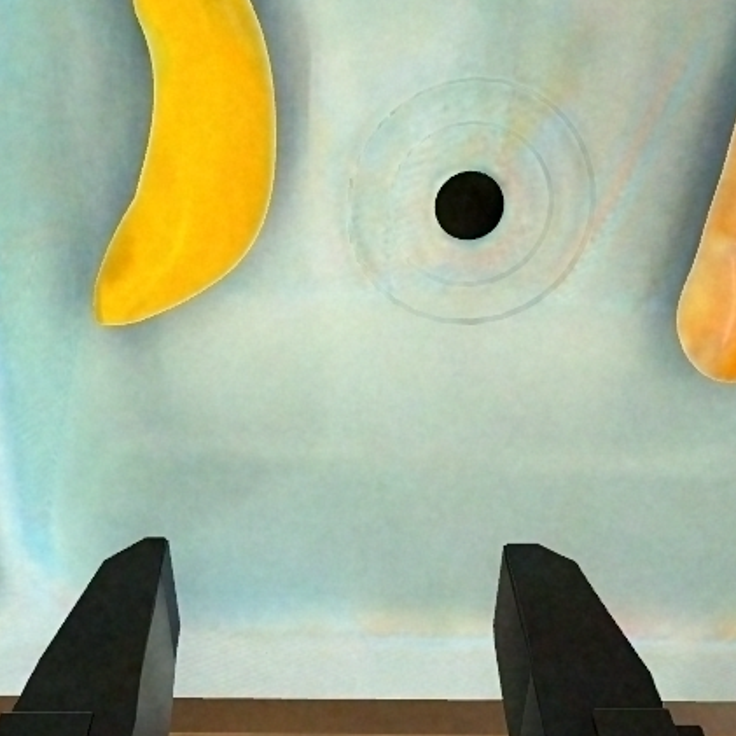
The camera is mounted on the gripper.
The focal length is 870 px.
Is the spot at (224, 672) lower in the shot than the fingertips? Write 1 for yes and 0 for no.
1.
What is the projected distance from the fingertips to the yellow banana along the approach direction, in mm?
About 66mm.
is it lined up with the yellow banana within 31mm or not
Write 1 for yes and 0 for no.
0
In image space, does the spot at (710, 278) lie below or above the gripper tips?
Above.
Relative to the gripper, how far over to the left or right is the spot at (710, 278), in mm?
Right 86mm.
